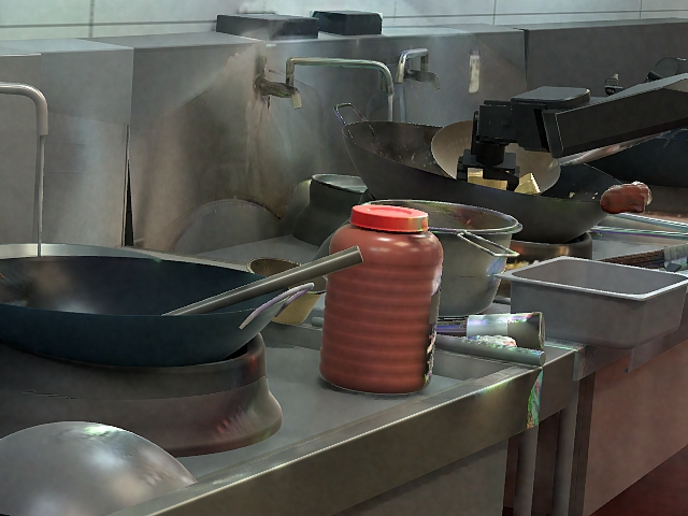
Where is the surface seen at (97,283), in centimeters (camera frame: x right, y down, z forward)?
(-36.6, 3.8, 317.9)

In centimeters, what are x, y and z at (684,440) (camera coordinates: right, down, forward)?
(72.5, 38.8, 456.4)

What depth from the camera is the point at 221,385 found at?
9.488 ft

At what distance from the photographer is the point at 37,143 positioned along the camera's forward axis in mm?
3902

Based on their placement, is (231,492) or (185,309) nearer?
(231,492)

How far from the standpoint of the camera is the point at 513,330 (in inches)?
137.09

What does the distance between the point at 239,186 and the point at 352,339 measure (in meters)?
1.427

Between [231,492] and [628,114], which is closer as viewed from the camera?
[231,492]

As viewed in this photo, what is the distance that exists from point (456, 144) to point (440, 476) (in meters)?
1.398

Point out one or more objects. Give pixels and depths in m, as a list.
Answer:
- tap spout [32,90]: 3.470 m
- red jar lid [363,215]: 3.266 m
- metal utensil handle [341,258]: 2.997 m
- grey rectangular metal tray [572,309]: 3.569 m

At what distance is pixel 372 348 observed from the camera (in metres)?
3.256

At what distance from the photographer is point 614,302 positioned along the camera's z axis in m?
3.532

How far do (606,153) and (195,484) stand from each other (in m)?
2.075

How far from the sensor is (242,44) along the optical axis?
4.657 m

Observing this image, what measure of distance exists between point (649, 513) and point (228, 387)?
2.954m

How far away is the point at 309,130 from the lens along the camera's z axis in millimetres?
4948

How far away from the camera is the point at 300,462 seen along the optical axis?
8.829 ft
